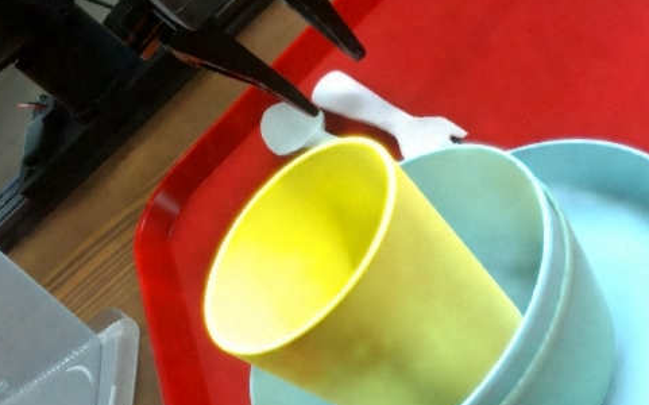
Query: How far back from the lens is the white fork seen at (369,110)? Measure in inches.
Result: 21.0
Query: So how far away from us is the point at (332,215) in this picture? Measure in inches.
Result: 14.3
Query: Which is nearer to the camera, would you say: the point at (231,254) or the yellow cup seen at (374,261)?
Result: yellow cup seen at (374,261)
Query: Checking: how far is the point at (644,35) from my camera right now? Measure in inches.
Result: 17.2
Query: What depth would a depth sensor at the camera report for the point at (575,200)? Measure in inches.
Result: 15.8
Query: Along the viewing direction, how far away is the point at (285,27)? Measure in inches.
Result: 27.5
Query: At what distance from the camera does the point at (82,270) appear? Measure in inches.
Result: 27.4
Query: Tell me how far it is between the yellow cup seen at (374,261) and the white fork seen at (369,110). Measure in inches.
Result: 9.7
